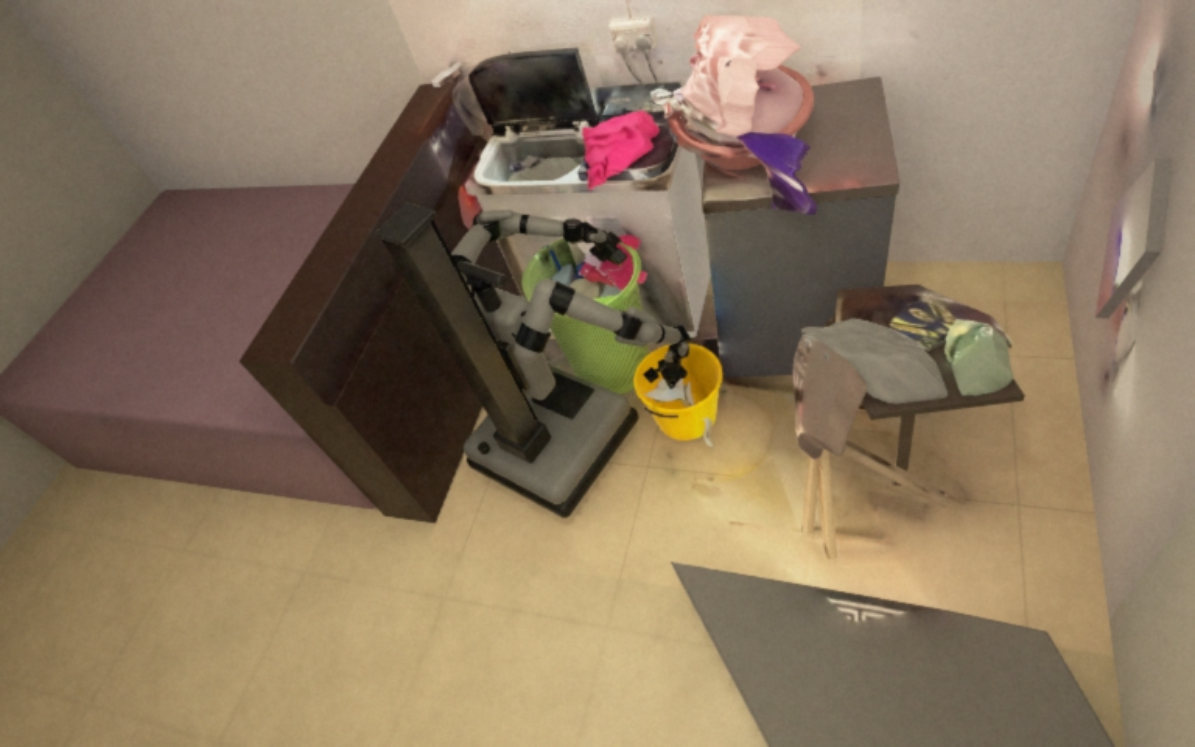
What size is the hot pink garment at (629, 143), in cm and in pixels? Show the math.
True span ≈ 25.1 cm
Edge pixels: (585, 159), (654, 135)
Span in the image = √((654 − 585)² + (159 − 135)²) = 73 px
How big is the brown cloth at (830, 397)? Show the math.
True span ≈ 28.9 cm
Edge pixels: (830, 348), (830, 452)
Span in the image = 452 − 348 = 104 px
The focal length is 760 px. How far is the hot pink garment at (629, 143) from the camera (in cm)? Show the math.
Distance from the camera = focal length × true span / span in the image = 760 × 25.1 / 73 = 261.3 cm
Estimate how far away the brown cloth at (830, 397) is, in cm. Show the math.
Distance from the camera = focal length × true span / span in the image = 760 × 28.9 / 104 = 211.2 cm
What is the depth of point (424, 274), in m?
2.00
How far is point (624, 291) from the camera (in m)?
2.55
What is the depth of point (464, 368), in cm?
234.7
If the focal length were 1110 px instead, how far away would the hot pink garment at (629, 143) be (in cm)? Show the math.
Distance from the camera = focal length × true span / span in the image = 1110 × 25.1 / 73 = 381.7 cm
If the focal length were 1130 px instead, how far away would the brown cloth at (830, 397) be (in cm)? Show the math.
Distance from the camera = focal length × true span / span in the image = 1130 × 28.9 / 104 = 314.0 cm
